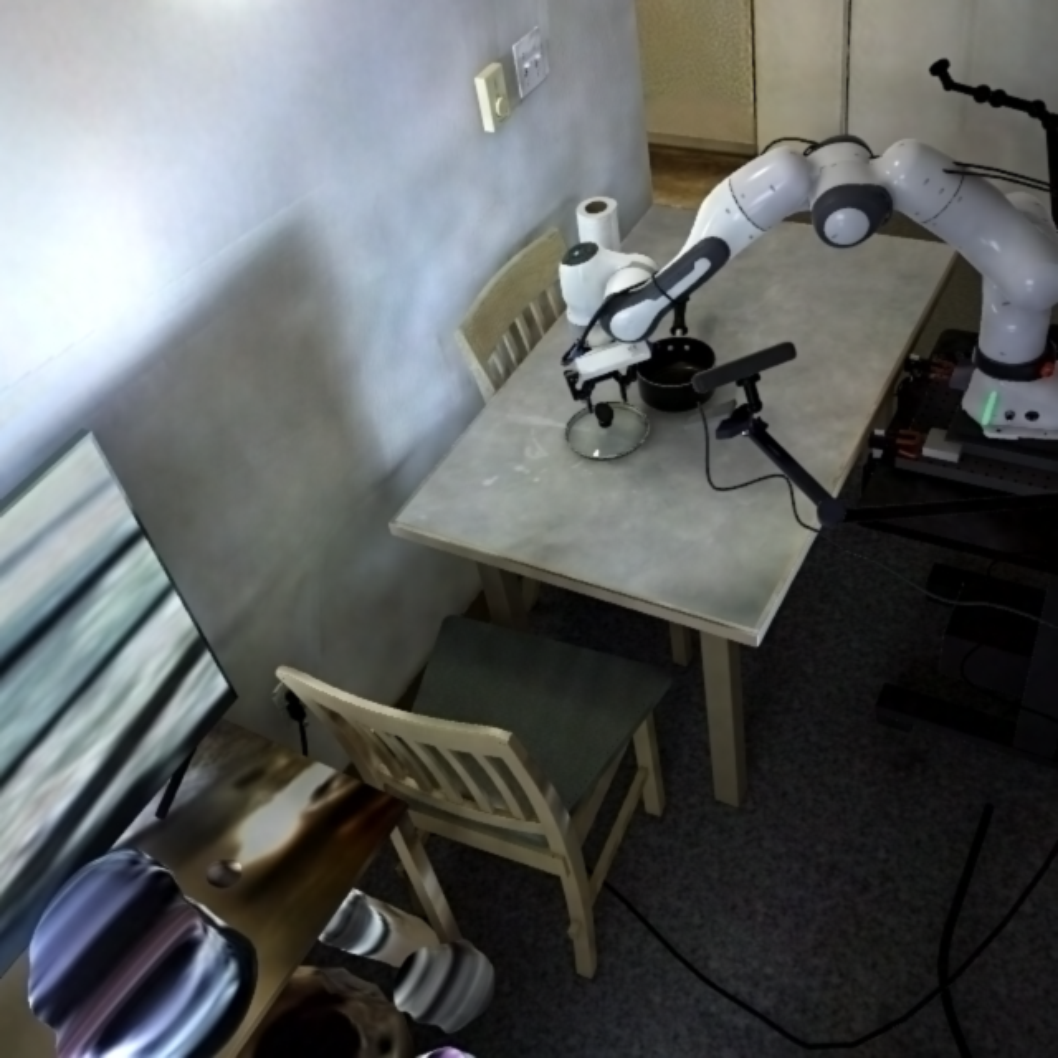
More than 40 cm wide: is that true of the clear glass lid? no
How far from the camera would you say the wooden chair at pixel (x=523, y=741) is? 224 cm
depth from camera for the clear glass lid 233 cm
